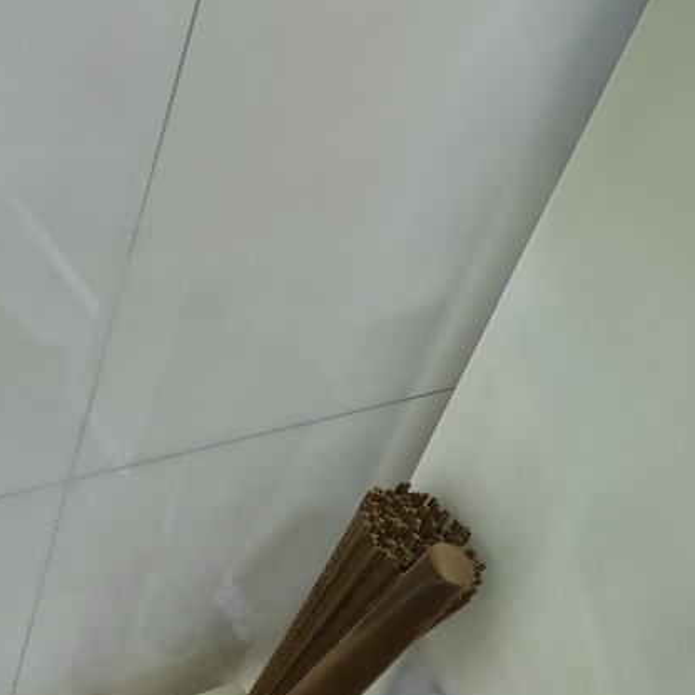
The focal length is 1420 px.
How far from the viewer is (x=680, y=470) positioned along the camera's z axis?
1.920 feet

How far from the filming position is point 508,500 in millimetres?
667

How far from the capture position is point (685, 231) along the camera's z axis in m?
0.571

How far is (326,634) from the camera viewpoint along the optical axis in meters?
0.685

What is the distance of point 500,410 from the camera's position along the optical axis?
2.179 ft

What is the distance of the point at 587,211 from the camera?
2.000ft

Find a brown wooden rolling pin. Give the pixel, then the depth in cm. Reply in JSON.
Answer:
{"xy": [426, 583], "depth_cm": 61.6}

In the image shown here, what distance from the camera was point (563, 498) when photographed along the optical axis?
638mm

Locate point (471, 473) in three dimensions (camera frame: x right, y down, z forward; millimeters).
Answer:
(59, 61, 685)

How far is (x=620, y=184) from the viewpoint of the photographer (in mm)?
594
